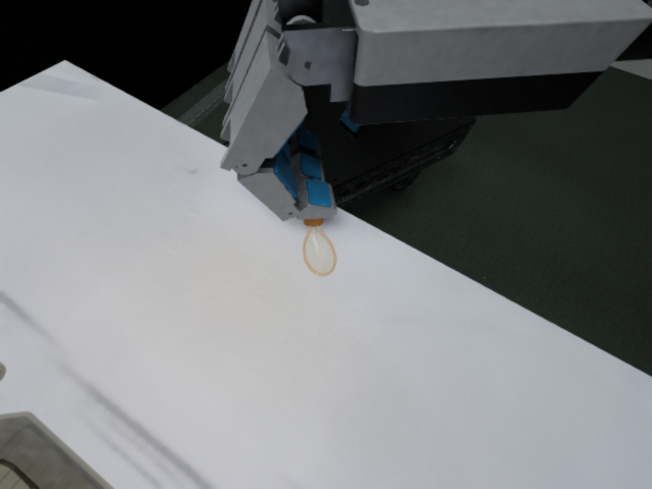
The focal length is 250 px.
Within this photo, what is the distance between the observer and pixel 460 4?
0.305 feet

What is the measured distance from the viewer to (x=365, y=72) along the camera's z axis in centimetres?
9.7

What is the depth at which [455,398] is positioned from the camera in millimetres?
176

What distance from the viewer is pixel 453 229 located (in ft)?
3.375

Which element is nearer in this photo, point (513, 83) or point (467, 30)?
point (467, 30)

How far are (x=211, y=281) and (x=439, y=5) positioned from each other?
0.688 feet

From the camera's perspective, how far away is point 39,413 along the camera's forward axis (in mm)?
161

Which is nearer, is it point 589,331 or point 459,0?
point 459,0

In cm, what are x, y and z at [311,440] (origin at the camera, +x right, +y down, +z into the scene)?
(-0.9, 12.5, 16.1)

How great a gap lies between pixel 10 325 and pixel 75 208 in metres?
0.101

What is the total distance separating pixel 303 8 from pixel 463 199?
1.174m

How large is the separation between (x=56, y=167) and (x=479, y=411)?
1.374ft

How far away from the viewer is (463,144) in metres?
1.252

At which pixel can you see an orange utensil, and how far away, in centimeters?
(316, 258), 21.0 centimeters

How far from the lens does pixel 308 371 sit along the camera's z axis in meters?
0.179

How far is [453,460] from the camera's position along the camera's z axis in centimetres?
16.0

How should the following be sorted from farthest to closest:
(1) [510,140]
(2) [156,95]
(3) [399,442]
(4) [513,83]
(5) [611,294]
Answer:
(1) [510,140]
(2) [156,95]
(5) [611,294]
(3) [399,442]
(4) [513,83]

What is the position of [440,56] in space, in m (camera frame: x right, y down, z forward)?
(0.043, -0.070, 0.095)
